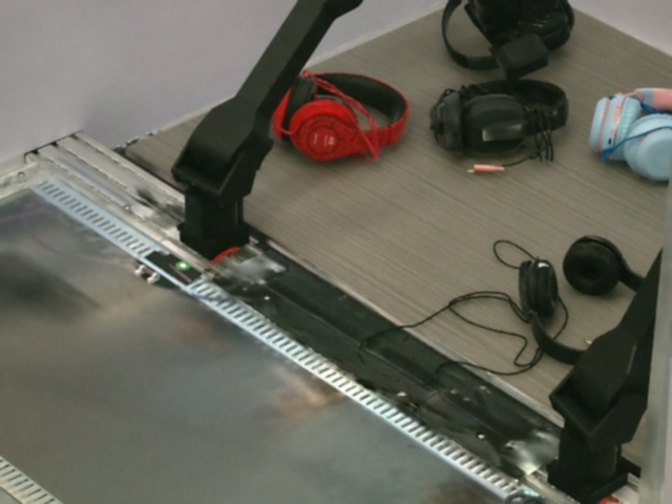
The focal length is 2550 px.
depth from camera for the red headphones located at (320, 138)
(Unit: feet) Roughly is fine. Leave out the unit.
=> 10
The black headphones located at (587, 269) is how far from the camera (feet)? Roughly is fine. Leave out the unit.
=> 10
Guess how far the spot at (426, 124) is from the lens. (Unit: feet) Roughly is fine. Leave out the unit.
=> 11
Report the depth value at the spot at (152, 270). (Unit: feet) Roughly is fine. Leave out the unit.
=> 10
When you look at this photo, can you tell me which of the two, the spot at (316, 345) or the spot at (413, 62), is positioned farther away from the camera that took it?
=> spot at (413, 62)
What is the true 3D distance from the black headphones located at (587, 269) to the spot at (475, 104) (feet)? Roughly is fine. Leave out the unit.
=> 1
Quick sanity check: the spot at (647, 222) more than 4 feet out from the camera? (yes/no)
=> yes
